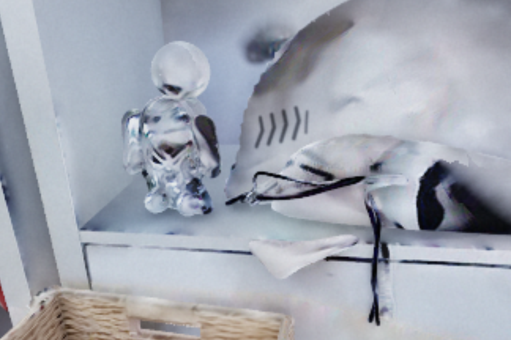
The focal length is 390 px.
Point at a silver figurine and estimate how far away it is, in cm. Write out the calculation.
Position in the image: (177, 125)
Endpoints: (159, 49), (177, 209)
Size in pixels = sqrt((177 - 159)^2 + (209 - 49)^2) = 161 px
Physical size ≈ 18.7 cm
Depth = focal length * physical size / size in pixels = 390 * 18.7 / 161 = 45.3 cm
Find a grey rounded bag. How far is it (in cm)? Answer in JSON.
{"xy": [363, 147], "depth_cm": 41.8}
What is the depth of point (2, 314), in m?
0.849
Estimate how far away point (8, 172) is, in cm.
43.3
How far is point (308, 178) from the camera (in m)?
0.428
